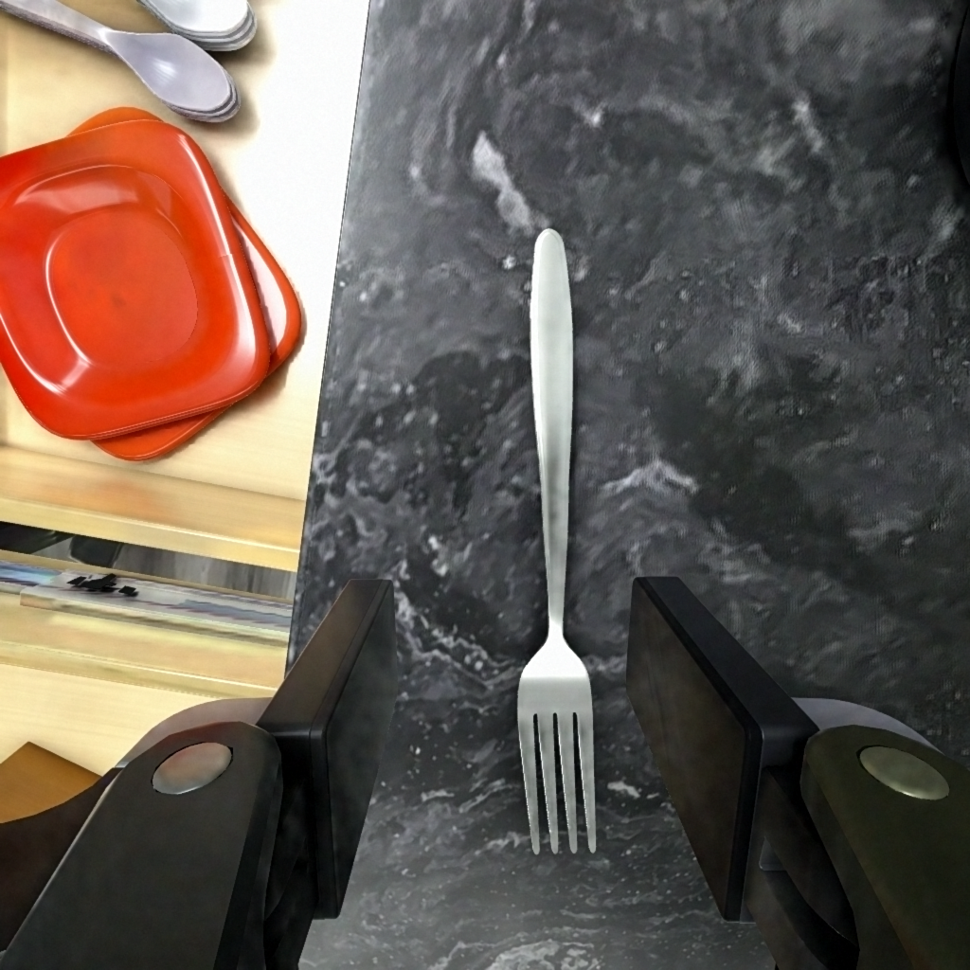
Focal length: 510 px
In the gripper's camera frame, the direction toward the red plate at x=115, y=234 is up.
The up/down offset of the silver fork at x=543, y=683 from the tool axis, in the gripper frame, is 6 centimetres down.
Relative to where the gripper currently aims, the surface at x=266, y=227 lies 13 centimetres left and 13 centimetres up.
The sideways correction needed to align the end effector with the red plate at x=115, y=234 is 21 centimetres left.
